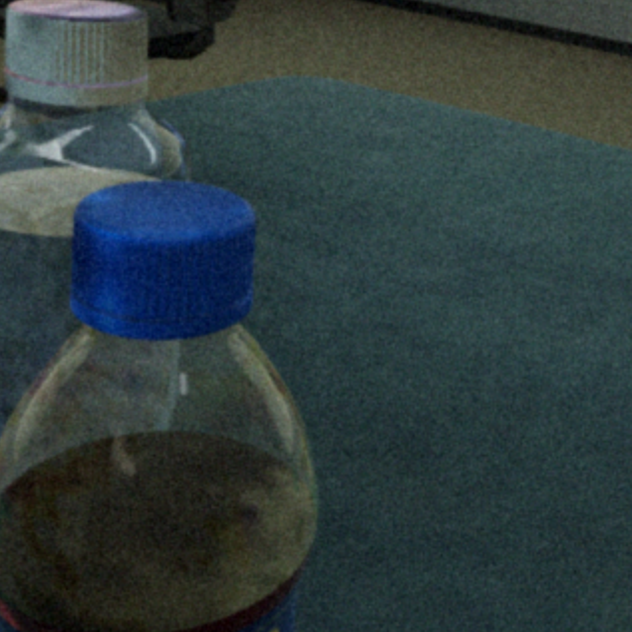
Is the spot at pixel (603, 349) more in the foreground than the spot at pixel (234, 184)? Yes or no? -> Yes
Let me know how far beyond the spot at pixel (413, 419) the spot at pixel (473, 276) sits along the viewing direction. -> 140 mm
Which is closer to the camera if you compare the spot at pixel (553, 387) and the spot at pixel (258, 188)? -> The spot at pixel (553, 387)
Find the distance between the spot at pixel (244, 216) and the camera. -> 177 mm
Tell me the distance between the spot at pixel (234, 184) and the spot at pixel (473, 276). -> 193 mm
